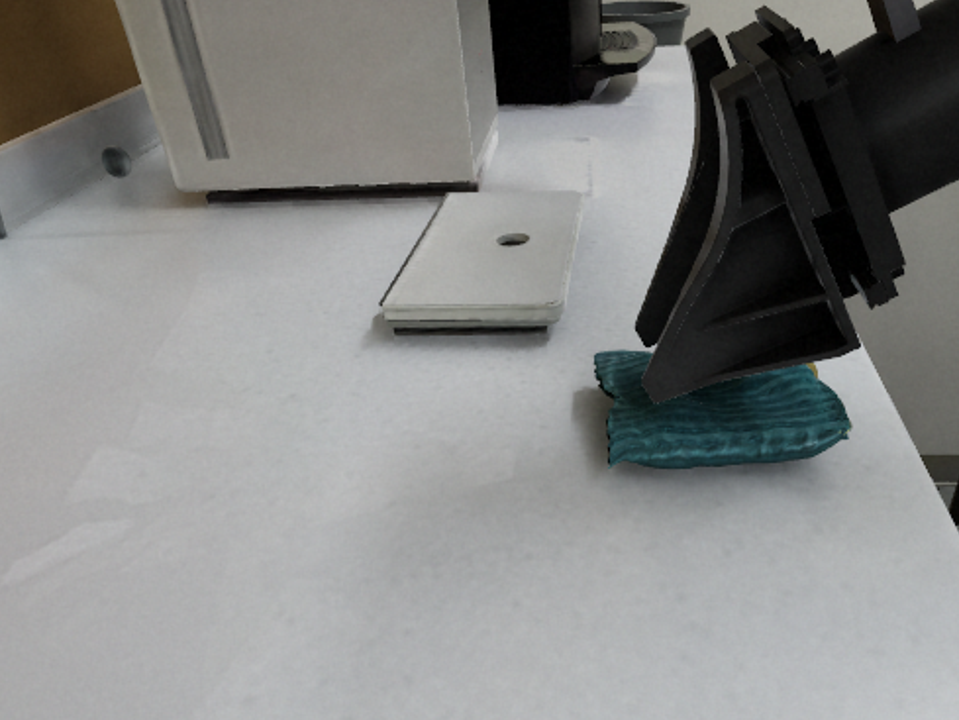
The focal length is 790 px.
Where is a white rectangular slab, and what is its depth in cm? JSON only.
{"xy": [448, 285], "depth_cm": 44.2}
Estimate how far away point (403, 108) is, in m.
0.588
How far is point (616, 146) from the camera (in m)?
0.745
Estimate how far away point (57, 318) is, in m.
0.479
